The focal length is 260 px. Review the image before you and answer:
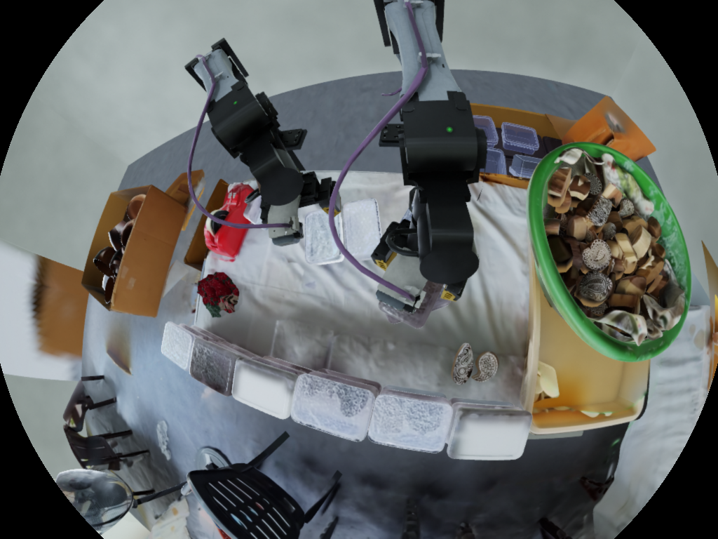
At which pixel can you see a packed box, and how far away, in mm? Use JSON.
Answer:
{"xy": [465, 439], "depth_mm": 320}

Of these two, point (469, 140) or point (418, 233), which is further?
point (418, 233)

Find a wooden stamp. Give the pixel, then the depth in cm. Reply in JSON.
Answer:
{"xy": [589, 285], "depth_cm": 27.8}

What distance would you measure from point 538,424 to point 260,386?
0.53 m

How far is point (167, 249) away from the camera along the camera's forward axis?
73.6 cm

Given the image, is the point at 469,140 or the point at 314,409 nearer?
the point at 469,140

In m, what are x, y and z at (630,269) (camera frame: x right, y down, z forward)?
(0.459, -0.001, 0.257)

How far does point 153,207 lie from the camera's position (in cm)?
64.3

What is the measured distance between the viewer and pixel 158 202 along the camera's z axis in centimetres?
65.8

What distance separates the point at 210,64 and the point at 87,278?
43.48 inches

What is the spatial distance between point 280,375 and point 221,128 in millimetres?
401

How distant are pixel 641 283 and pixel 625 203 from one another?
0.18 meters

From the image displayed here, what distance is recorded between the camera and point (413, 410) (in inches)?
14.17

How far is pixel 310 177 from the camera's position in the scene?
0.42 metres

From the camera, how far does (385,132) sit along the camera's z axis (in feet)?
2.11

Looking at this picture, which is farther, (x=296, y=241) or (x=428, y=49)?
(x=296, y=241)

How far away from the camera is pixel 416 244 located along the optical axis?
0.32 meters

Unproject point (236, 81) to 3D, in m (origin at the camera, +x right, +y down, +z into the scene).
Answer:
(-0.171, -0.264, 0.261)

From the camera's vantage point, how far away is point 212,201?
0.93 m
